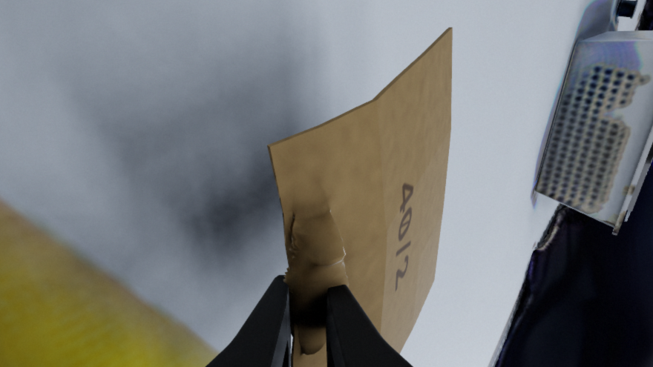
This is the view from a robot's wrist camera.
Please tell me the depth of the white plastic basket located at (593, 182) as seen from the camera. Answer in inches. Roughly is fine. Roughly 26 in
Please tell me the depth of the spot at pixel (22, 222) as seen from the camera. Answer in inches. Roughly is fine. Roughly 4 in
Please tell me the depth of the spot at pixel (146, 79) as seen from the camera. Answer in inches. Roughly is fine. Roughly 5 in
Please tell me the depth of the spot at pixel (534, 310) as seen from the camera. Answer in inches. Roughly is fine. Roughly 38 in
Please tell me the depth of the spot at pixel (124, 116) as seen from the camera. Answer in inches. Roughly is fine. Roughly 5 in
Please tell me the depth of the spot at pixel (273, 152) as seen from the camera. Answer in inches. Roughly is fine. Roughly 4 in
